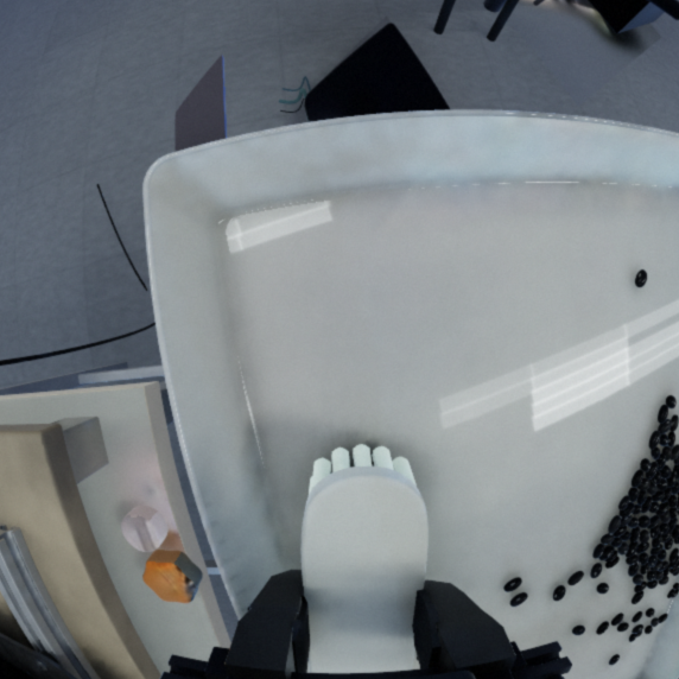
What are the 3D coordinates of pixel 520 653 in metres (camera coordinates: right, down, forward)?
(0.044, 0.076, 0.062)

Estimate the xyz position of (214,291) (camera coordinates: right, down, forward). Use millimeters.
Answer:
(-41, -16, 119)

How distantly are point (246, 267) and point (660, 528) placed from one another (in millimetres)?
237

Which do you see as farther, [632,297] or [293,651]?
[632,297]

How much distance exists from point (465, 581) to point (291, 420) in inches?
4.06

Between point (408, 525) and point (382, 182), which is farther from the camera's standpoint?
point (382, 182)

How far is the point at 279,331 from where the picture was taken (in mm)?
127

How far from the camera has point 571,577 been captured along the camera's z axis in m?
0.132

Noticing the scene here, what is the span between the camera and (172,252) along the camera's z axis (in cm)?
10.1

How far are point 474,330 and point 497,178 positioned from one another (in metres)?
0.058

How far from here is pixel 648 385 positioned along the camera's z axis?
5.12 inches

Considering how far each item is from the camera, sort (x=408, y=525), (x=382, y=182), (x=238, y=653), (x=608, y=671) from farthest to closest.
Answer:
(x=608, y=671)
(x=382, y=182)
(x=408, y=525)
(x=238, y=653)

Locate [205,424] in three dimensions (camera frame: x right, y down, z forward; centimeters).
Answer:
(-4.0, 2.5, 10.6)

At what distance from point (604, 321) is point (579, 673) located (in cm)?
22.8

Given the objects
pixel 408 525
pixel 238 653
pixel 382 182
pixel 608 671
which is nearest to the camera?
pixel 238 653

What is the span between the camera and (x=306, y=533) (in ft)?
0.302

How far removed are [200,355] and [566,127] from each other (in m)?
0.140

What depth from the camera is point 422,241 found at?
4.95 inches

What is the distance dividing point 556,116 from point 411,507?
4.92 inches

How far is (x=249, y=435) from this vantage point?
0.414 feet

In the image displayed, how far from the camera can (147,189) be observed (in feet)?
0.302

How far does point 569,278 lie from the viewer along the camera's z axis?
0.417ft

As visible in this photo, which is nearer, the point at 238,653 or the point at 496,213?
the point at 238,653
